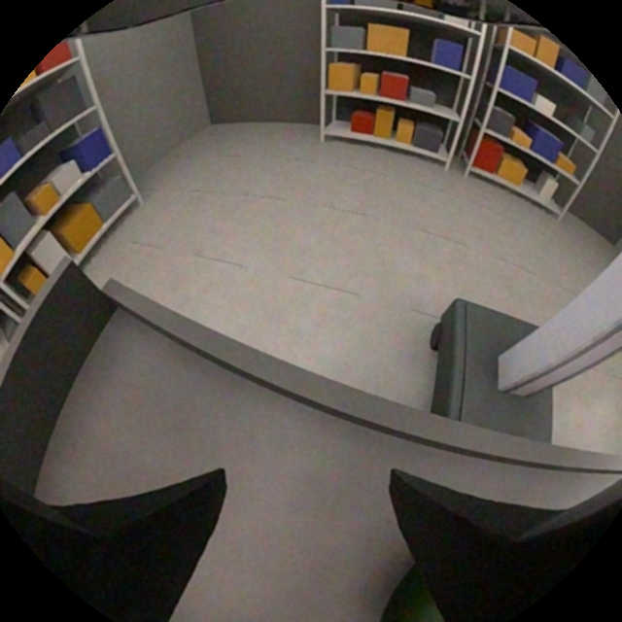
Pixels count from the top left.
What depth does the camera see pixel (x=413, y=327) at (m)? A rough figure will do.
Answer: 1.07m
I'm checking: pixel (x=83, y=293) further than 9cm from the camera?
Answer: yep
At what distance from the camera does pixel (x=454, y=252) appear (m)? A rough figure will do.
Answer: 1.31m
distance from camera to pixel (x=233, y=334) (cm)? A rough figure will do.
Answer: 106cm
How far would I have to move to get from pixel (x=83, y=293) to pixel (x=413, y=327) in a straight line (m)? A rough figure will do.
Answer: 1.13m
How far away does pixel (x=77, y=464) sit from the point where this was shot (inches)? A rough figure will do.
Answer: 5in
